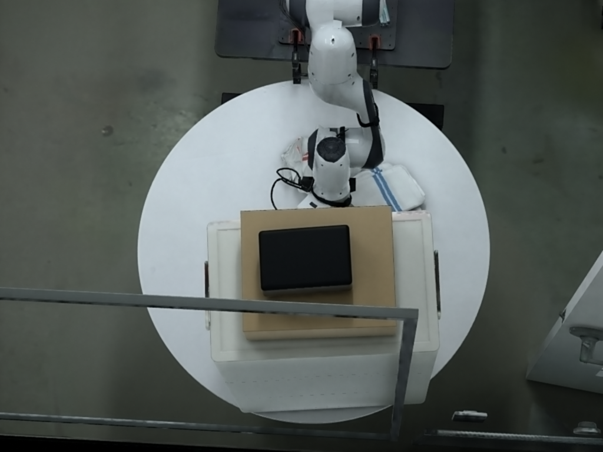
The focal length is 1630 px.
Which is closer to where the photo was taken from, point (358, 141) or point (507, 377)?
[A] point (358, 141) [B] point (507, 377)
A

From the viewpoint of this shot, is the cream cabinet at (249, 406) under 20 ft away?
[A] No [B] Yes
B

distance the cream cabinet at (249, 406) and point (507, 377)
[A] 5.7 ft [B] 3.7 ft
B

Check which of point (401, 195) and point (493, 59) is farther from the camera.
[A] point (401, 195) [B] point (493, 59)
B

